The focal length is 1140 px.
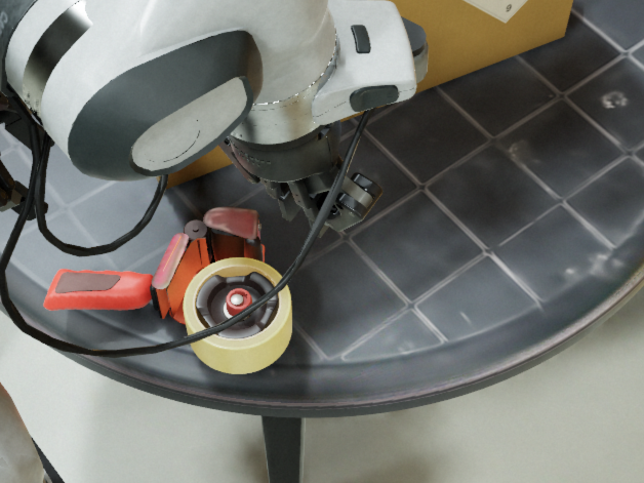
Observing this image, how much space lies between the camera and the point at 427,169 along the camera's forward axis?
46.95 inches

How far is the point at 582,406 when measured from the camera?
180.4cm

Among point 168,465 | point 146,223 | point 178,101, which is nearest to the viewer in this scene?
point 178,101

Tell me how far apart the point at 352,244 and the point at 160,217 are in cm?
19.7

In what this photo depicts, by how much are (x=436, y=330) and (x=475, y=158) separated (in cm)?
21.5

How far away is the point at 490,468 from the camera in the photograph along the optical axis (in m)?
1.745

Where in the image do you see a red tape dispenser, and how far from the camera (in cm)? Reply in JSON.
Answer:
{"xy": [120, 291], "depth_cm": 105.6}

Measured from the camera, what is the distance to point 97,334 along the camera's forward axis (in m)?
1.088

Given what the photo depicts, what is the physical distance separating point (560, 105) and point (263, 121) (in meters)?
0.651

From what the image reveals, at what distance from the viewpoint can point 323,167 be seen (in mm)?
751

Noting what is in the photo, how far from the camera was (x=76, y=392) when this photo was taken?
71.31 inches

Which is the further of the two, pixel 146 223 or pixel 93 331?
pixel 93 331

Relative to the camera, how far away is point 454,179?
46.66 inches

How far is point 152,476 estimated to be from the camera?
173.4cm

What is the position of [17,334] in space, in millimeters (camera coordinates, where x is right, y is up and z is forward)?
(-499, -153, 1868)

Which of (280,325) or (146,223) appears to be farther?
(280,325)

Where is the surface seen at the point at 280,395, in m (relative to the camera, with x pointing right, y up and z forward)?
(-0.039, -0.144, 1.061)

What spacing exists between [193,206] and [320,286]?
0.162m
